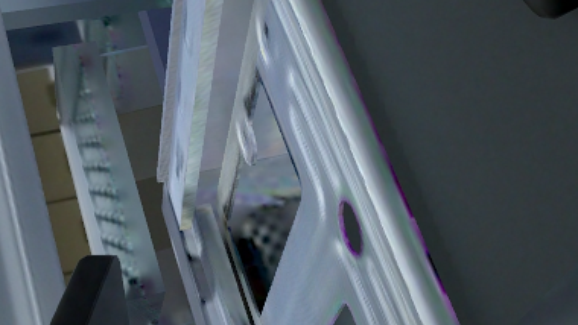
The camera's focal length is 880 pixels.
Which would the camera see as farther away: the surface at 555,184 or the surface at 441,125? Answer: the surface at 441,125
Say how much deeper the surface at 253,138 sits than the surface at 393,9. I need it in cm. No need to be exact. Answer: 9 cm
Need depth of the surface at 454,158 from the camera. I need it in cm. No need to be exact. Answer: 13 cm
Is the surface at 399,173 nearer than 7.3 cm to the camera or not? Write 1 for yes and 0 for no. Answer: 0
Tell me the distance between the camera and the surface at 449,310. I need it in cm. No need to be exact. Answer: 14 cm
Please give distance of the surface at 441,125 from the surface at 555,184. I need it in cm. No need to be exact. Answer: 3 cm
